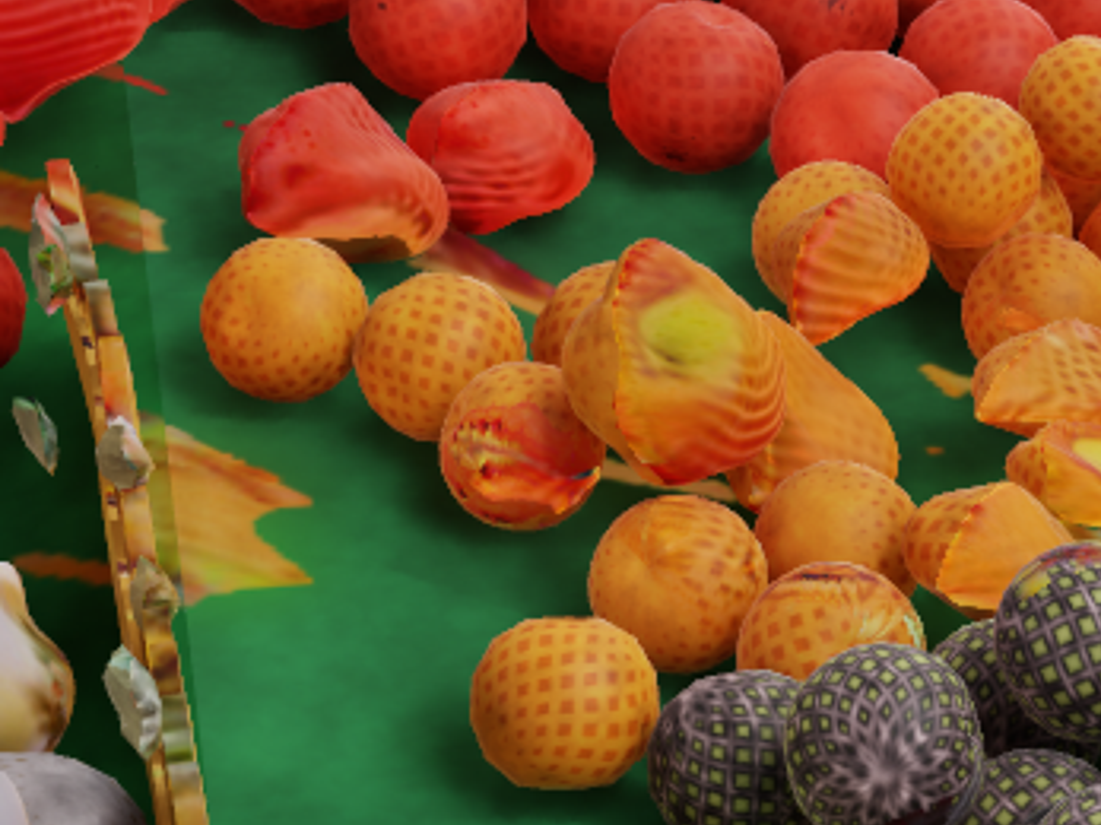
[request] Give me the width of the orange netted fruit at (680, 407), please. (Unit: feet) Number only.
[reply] 0.3
